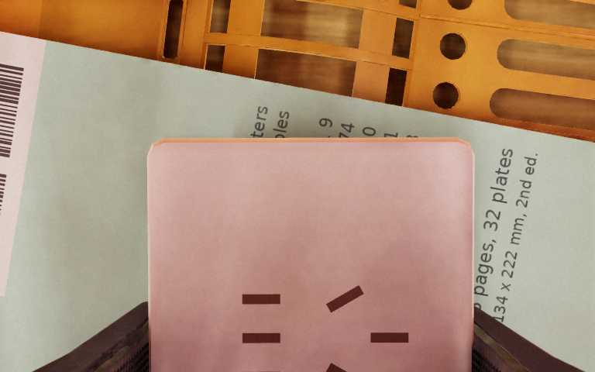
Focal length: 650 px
(1) Which is farther out, the spot at pixel (158,323) or the spot at pixel (501,55)?
Solution: the spot at pixel (501,55)
(2) Distance of the spot at pixel (347,330) from the lens? A rough figure will do.
Solution: 0.12 metres
(3) What is the distance between the camera and the spot at pixel (436,72)? A rough figure will do.
Solution: 0.21 metres
(4) how far away is the spot at pixel (421,143) from the camera in this shot
A rough figure will do.
Solution: 0.12 metres
(5) closer one? the spot at pixel (534,349) / the spot at pixel (8,1)
Solution: the spot at pixel (534,349)
